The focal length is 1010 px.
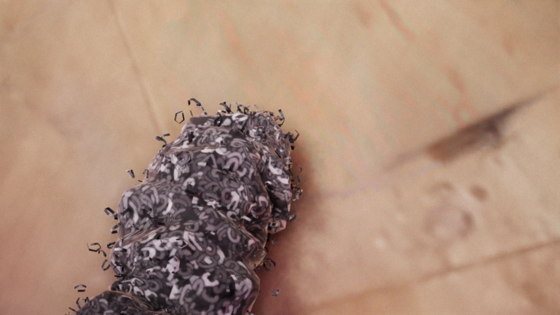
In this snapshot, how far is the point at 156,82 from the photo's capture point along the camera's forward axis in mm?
401

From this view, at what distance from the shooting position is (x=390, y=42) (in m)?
0.43

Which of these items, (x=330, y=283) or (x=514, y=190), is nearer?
(x=330, y=283)

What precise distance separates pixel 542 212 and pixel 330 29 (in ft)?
0.39

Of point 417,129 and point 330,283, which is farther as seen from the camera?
point 417,129

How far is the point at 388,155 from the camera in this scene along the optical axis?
387mm

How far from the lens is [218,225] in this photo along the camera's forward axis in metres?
0.31

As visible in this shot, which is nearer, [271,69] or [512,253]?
[512,253]

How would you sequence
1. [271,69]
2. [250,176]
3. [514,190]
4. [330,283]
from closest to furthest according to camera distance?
[250,176]
[330,283]
[514,190]
[271,69]

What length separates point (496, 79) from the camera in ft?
1.37

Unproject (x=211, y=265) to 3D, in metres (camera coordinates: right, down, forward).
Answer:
(-0.020, 0.032, 0.304)

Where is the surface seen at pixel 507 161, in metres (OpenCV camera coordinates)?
(0.088, 0.002, 0.390)

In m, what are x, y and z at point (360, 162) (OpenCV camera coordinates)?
(0.031, 0.002, 0.384)

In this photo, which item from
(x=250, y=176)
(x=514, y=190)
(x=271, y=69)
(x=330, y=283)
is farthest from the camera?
(x=271, y=69)

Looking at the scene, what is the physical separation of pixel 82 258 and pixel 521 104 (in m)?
0.19

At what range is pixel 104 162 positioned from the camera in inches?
14.73

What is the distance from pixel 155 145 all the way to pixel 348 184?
0.242 feet

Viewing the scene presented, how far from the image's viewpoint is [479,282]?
0.35 meters

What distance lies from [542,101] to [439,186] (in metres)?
0.07

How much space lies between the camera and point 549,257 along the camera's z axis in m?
0.36

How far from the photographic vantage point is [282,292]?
0.35m

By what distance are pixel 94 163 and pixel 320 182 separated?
84 mm

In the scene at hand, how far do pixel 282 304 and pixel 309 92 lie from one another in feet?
0.32
